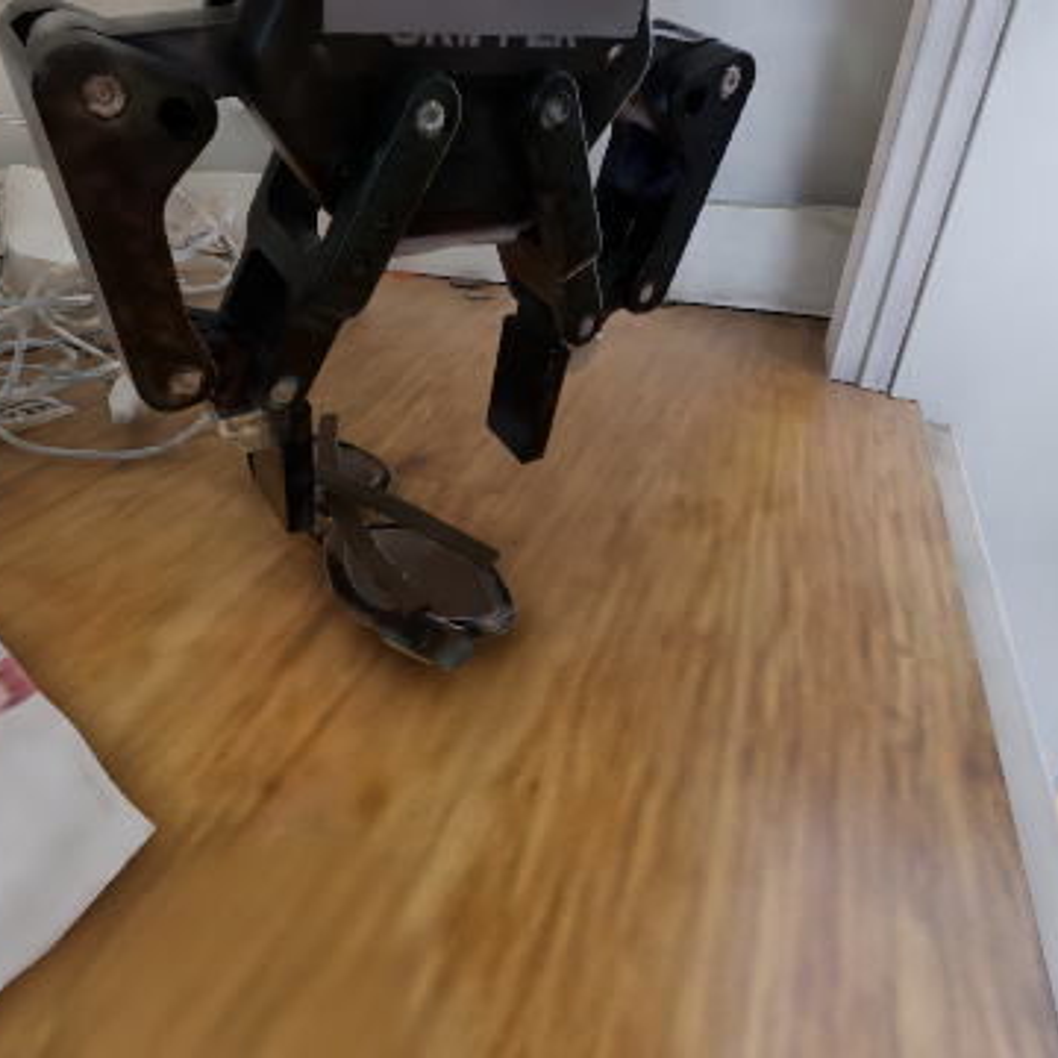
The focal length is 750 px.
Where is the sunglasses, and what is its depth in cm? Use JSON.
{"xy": [386, 571], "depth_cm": 18.8}
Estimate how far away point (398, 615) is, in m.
0.179
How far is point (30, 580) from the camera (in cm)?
21.1
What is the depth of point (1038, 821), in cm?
15.5
